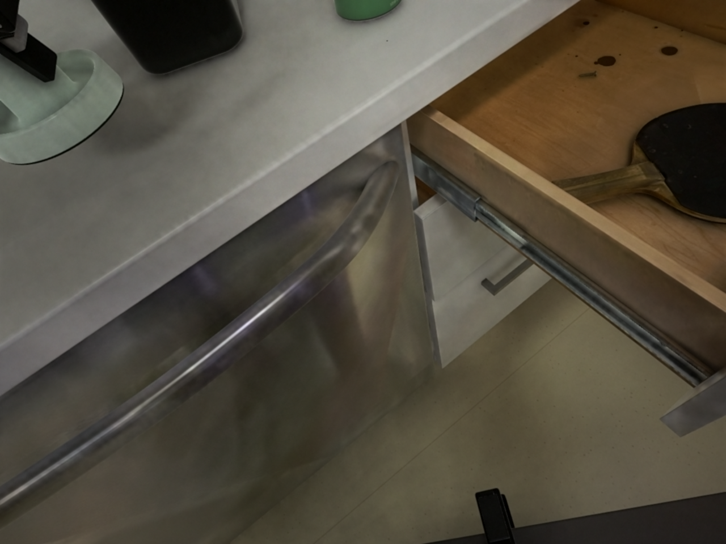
[request] Compare the spot at [301, 489] with the spot at [70, 511]: which one is closer to the camera?
[1] the spot at [70, 511]
[2] the spot at [301, 489]
[reply] 1
[request] Compare the spot at [537, 517] with the spot at [345, 233]: which one is closer to the camera?
[1] the spot at [537, 517]
[2] the spot at [345, 233]
[reply] 2
[request] Compare the spot at [671, 170] with the spot at [476, 324]: which one is closer to the camera?
[1] the spot at [671, 170]
[2] the spot at [476, 324]
[reply] 1
[request] The spot at [219, 133] — depth?
[1] 19.2 centimetres
[2] 36.1 centimetres
[reply] 2
